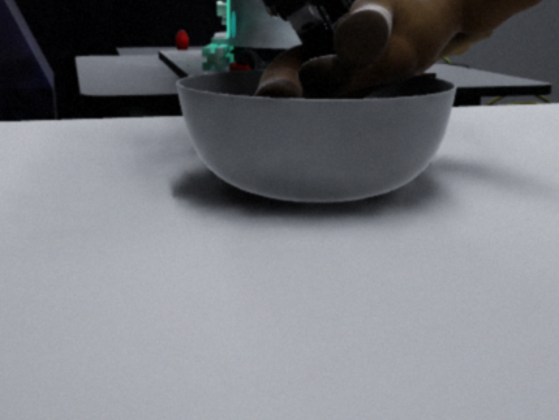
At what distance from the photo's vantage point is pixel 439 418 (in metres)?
0.211

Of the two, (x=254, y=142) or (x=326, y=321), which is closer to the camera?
(x=326, y=321)

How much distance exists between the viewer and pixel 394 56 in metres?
0.430

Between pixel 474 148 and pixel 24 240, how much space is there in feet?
1.214

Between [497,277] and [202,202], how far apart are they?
18.3 cm

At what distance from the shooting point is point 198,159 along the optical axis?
54.6cm

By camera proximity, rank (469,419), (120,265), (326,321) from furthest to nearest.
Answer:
1. (120,265)
2. (326,321)
3. (469,419)

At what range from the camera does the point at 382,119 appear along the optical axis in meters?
0.382

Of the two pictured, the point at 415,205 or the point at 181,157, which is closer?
the point at 415,205

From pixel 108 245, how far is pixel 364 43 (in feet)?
0.538

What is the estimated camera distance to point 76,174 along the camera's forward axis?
500 millimetres

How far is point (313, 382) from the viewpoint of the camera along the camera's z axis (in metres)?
0.231

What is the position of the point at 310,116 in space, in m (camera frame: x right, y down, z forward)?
(0.016, -0.048, 0.376)

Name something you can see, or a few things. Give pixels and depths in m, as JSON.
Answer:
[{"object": "grey bowl", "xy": [342, 136], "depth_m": 0.381}]

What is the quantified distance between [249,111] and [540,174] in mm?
233

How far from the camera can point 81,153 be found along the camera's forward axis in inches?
22.28

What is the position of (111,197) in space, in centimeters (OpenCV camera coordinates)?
(-10.0, -0.7, 44.3)

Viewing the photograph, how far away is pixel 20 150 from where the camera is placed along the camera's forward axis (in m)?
0.574
